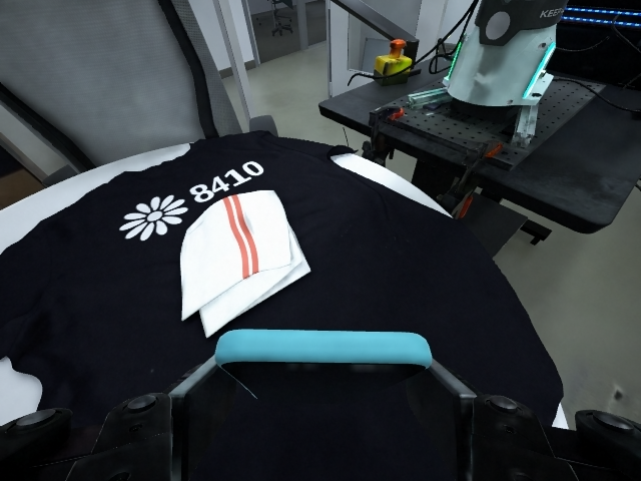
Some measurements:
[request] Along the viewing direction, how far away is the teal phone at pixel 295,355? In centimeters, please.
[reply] 7.0
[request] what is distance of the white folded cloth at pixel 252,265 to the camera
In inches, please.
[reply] 12.9
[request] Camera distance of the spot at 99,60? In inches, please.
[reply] 17.5
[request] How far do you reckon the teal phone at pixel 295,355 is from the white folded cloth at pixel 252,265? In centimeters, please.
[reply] 27.0
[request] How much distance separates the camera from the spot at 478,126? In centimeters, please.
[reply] 47.5
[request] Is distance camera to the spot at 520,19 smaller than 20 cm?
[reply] no
